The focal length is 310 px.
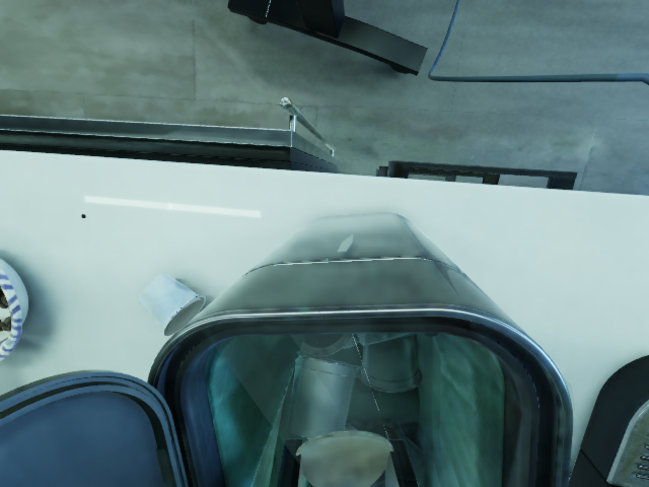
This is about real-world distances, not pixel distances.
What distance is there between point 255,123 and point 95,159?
0.885 m

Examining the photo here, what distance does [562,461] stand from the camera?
8.2cm

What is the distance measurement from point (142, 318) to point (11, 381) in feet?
0.715

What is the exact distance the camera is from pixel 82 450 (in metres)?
0.077

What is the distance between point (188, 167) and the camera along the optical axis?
0.976 feet

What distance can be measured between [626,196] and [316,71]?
101.0 centimetres

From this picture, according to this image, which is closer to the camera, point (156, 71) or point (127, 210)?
point (127, 210)

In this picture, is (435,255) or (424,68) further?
(424,68)

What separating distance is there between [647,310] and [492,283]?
13.6 cm

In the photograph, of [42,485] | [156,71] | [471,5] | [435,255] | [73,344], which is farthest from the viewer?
[156,71]

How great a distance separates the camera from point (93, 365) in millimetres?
365

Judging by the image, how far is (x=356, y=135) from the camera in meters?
1.084

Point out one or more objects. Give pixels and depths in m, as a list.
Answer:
- white coffee pod (163,292): 0.290 m
- blue cable (577,77): 0.385 m
- drip tray (623,394): 0.273 m

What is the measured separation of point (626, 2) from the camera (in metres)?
0.909

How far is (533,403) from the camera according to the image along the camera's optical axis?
84mm

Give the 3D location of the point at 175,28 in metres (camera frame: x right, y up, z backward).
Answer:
(-0.525, 0.758, -1.079)

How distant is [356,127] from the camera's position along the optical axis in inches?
42.43

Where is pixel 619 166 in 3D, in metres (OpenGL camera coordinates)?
(0.970, 0.252, -1.005)
